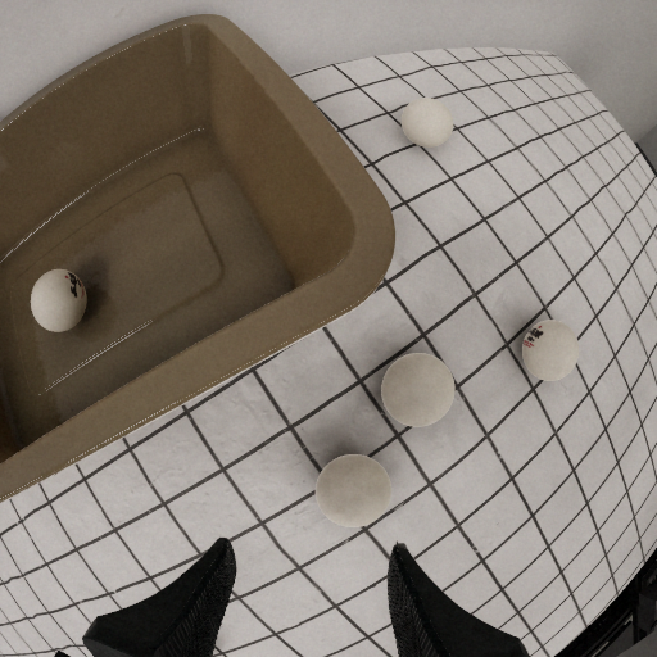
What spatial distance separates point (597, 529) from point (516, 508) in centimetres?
10.9

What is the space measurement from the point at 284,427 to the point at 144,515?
0.363 ft

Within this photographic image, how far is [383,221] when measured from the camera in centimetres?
10.7

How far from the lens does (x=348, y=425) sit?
7.18 inches

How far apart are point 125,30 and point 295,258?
201 mm

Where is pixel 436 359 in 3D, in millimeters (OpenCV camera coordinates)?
(55, 16, 162)

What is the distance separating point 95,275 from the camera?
0.184m

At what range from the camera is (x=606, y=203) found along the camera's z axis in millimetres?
236

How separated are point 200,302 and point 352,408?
0.357 feet

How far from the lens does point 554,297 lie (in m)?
0.209

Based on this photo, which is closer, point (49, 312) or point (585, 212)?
point (49, 312)

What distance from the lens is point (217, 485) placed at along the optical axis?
170mm

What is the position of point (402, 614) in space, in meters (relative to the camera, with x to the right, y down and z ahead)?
(0.024, 0.094, 0.079)

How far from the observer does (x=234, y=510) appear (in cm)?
16.8

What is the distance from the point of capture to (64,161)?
0.537 feet

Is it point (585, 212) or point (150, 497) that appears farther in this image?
point (585, 212)
